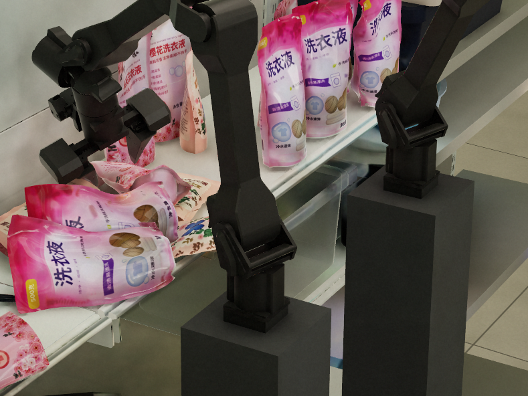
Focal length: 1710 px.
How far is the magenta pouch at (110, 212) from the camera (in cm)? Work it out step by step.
Physical size ≈ 20.3 cm
Endpoints: (27, 212), (176, 212)
Size in the image = 176 − 27 = 149 px
Distance = focal length × physical size ÷ size in the image = 1710 × 20.3 ÷ 149 = 233.0 cm
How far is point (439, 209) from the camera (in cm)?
245.4
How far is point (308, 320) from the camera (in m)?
2.16
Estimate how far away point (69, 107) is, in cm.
236.5
